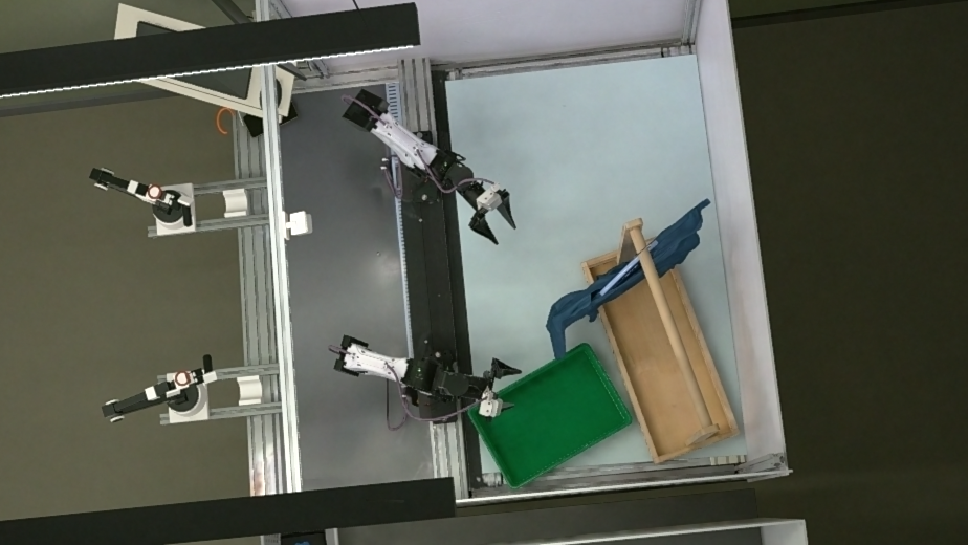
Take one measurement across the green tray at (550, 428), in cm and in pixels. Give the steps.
Physical size ≈ 37.4 cm
Opposite edges: (489, 450), (610, 381)
Size in the image = √((610 - 489)² + (450 - 381)²) = 139 px
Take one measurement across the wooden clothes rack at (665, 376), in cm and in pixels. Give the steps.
Physical size ≈ 57.2 cm
Opposite edges: (620, 243), (697, 449)
Size in the image = √((697 - 620)² + (449 - 243)²) = 220 px
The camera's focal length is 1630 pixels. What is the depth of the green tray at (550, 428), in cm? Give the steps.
Distance = focal length · physical size / size in the image = 1630 · 37.4 / 139 = 438.6 cm
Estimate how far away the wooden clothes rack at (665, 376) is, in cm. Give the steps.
Distance = focal length · physical size / size in the image = 1630 · 57.2 / 220 = 423.8 cm
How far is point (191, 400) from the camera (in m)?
4.393
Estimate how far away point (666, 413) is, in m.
4.372
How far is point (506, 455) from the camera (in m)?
4.400
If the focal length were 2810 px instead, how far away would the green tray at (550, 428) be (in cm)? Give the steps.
Distance = focal length · physical size / size in the image = 2810 · 37.4 / 139 = 756.1 cm
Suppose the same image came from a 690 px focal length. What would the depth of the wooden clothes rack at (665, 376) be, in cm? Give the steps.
Distance = focal length · physical size / size in the image = 690 · 57.2 / 220 = 179.4 cm
